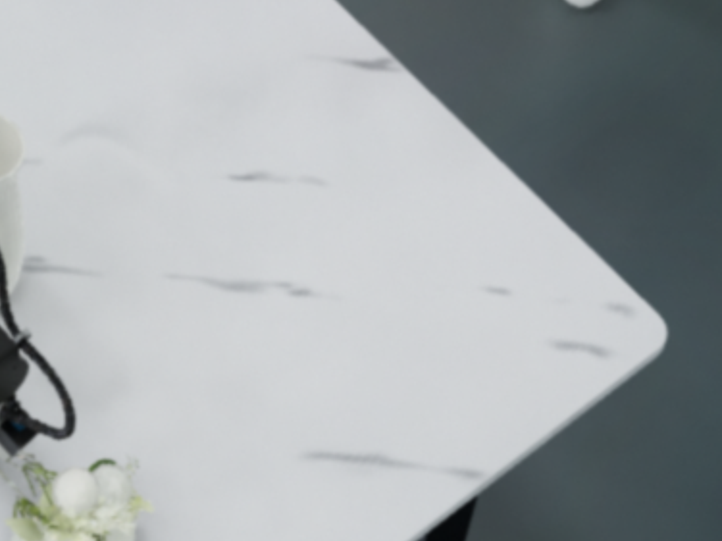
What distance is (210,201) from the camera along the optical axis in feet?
15.38

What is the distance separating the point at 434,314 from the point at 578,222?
1006 millimetres

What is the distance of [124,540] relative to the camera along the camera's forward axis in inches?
175.34

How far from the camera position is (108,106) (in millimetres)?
4731

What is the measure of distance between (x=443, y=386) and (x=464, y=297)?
0.10 meters

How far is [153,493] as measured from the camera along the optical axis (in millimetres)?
4519

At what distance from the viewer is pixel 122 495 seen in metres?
4.41

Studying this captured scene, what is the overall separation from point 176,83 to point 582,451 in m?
0.93

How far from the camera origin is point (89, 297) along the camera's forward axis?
181.86 inches

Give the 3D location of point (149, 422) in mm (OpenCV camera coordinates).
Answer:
(-197, 141, 4557)

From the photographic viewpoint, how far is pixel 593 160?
5.68 meters

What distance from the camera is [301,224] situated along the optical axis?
4.69m

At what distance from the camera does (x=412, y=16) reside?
18.874 feet

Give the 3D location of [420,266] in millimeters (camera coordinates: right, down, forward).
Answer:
(57, -4, 4678)

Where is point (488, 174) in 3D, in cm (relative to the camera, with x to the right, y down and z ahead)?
(12.3, -9.3, 474.1)
